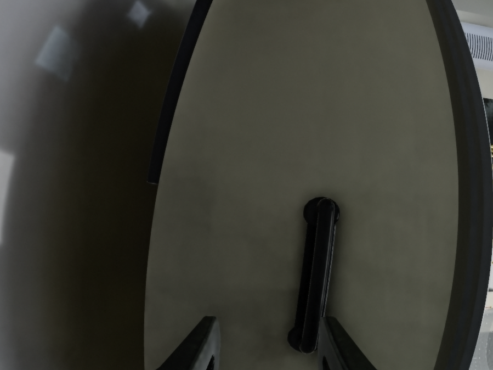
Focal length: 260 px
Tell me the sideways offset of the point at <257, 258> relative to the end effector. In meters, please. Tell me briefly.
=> Maybe 0.006 m left.
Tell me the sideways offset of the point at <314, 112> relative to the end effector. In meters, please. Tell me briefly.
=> Maybe 0.024 m right.
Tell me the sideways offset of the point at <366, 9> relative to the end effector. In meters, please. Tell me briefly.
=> Maybe 0.064 m right.
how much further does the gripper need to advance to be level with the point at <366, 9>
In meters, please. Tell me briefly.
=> 0.107 m in the pointing direction.
